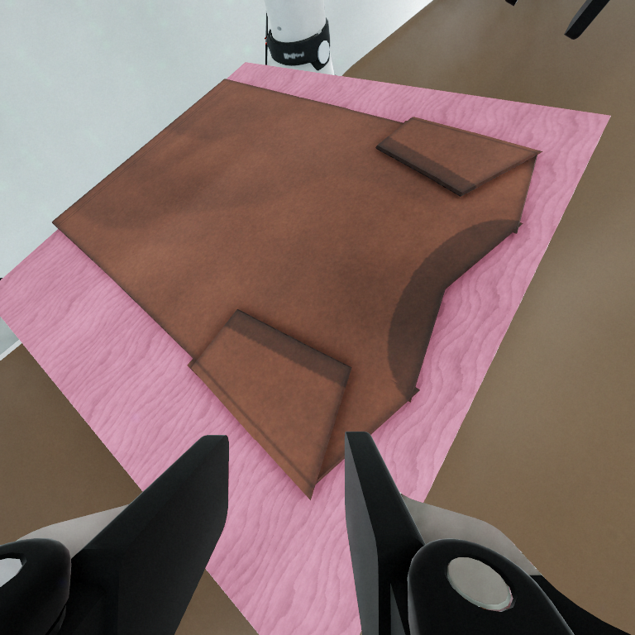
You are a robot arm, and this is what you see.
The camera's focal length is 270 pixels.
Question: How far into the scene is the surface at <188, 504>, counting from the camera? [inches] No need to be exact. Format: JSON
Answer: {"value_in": 2}

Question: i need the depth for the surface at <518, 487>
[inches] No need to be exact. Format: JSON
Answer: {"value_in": 9}

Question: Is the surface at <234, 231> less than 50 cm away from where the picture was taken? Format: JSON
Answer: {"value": true}

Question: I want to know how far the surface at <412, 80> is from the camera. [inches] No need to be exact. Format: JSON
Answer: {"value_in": 19}

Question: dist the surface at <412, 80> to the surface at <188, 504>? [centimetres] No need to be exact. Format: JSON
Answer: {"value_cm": 65}

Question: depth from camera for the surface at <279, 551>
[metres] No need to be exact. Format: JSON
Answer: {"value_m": 0.15}

